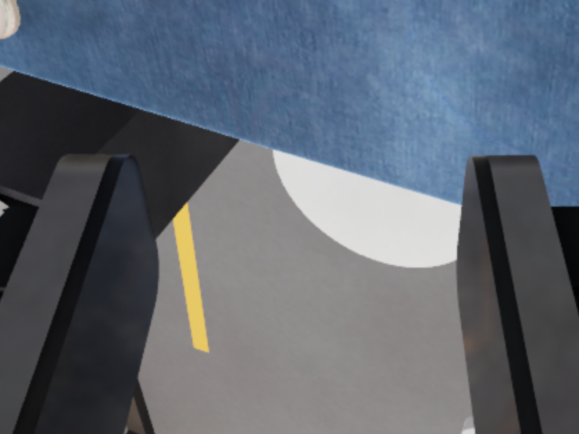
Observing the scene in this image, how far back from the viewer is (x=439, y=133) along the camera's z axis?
1.420ft

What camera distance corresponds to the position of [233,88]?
48.3 centimetres

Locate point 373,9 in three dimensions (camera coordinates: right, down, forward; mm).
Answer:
(40, -98, 400)

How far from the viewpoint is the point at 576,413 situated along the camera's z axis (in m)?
0.066

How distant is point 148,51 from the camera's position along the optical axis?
49.7 centimetres

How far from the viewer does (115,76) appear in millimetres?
526

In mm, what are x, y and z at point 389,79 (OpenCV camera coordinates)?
(50, -69, 424)

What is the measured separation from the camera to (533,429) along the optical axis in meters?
0.066

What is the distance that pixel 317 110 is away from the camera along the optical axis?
463mm

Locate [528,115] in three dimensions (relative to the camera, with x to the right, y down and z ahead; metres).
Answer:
(0.113, -0.048, 0.399)

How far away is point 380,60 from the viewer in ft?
1.374

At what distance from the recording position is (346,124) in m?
0.460
